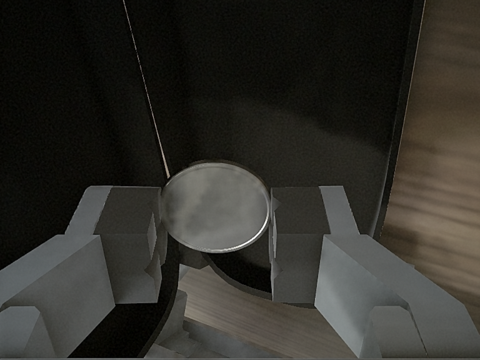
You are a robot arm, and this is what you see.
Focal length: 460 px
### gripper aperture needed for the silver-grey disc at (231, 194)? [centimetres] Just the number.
2.3

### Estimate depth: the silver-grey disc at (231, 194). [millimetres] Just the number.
95

